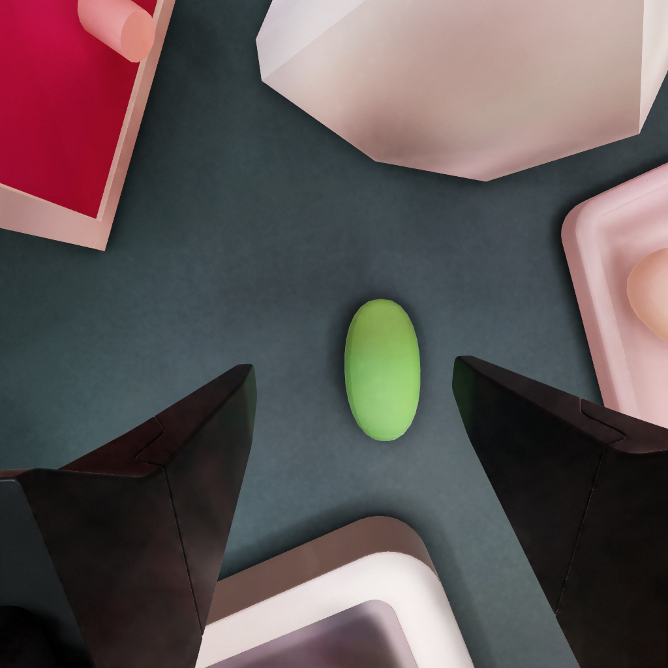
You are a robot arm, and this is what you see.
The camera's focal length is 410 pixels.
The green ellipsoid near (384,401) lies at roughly 16.9 centimetres from the camera.
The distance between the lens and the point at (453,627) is 17.1 centimetres.
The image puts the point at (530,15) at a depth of 9.6 centimetres.
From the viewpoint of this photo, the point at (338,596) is 16.8 centimetres away.
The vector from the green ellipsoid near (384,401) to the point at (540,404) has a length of 9.8 centimetres.
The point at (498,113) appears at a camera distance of 13.0 centimetres.
